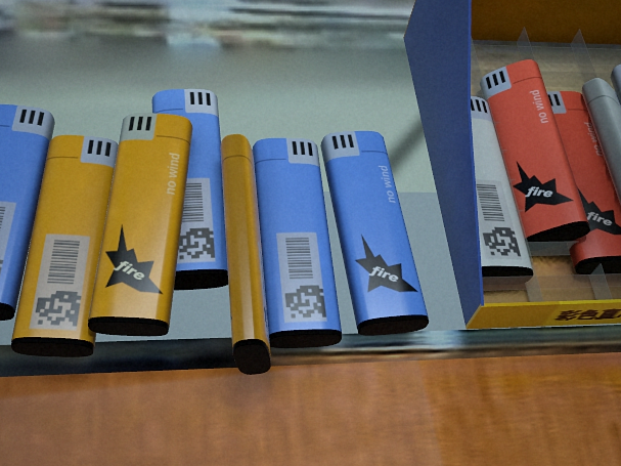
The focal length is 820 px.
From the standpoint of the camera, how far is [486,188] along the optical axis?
0.998 feet

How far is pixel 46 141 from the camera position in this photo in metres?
0.295

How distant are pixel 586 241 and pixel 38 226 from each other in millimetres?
193

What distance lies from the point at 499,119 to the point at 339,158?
70mm

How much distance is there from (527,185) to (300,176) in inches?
3.39

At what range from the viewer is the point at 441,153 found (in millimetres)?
310

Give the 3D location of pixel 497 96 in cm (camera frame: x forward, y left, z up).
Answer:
(33.1, -7.6, 5.5)

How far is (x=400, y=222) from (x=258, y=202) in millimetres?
52

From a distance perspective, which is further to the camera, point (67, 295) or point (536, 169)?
point (536, 169)

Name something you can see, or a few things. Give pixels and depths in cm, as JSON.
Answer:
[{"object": "yellow lighter", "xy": [244, 347], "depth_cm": 24.9}, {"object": "blue lighter", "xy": [359, 207], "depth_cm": 29.5}]

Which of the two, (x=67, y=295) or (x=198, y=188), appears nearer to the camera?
(x=67, y=295)

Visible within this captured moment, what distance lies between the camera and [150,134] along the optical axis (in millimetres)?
287

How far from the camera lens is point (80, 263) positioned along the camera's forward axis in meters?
0.268

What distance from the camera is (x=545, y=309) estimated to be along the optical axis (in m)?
0.279

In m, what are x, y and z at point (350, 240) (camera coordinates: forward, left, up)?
(0.289, -0.014, -0.003)

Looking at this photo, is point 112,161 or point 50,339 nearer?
point 50,339

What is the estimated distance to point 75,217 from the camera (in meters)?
0.277

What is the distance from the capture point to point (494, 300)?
0.293 meters
